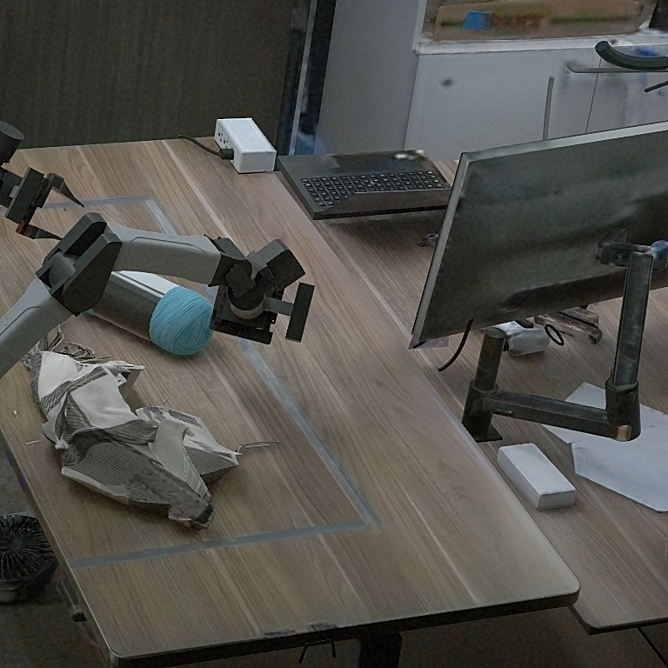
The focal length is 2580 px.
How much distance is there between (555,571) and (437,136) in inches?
92.42

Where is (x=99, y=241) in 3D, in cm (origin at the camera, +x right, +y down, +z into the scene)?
(-34.2, -13.5, 377.4)

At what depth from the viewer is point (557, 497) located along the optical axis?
4.125 meters

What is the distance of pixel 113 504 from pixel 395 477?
1.492 ft

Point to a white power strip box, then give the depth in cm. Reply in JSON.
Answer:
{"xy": [263, 154], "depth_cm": 481.5}

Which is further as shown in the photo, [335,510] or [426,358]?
[426,358]

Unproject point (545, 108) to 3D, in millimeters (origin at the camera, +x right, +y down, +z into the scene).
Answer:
(479, -510, 5840)

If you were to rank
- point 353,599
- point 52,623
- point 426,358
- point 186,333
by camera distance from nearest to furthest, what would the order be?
point 353,599
point 186,333
point 426,358
point 52,623

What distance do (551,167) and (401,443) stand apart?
0.524 meters

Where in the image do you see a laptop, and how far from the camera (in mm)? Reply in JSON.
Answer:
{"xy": [347, 175], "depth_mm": 4990}

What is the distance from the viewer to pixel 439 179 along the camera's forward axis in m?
5.024

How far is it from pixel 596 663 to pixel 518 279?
109.8cm

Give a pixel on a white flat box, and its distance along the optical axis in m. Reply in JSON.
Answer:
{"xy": [524, 472], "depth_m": 4.155}

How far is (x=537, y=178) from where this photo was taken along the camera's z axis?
4.221 meters

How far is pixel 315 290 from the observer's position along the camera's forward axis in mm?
4487

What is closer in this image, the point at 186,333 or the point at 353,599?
the point at 353,599

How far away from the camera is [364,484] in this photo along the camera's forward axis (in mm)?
3995

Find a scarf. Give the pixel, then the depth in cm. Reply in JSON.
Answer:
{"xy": [163, 452], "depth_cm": 386.2}

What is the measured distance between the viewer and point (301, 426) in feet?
13.494

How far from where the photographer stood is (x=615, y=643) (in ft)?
17.024

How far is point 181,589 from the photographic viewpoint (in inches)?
145.98
